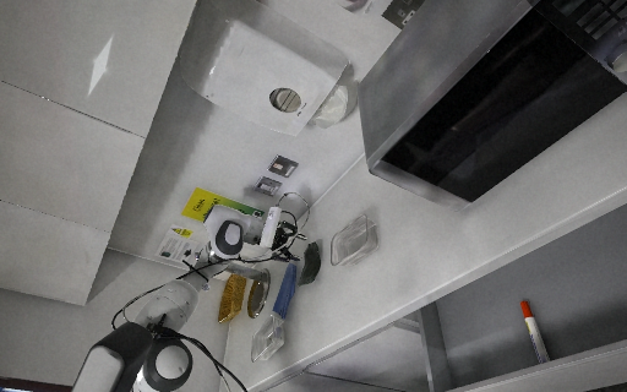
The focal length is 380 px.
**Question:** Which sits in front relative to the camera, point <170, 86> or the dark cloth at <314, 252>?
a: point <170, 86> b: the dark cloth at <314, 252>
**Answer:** a

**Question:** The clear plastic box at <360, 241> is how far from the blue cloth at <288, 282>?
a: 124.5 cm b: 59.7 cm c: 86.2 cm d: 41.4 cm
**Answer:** d

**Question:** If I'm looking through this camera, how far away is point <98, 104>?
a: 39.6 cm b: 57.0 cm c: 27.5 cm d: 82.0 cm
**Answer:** d

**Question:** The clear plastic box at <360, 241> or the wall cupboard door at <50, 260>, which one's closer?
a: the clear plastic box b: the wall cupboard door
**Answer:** a

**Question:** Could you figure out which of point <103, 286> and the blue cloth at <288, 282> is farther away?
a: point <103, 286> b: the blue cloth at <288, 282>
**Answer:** a

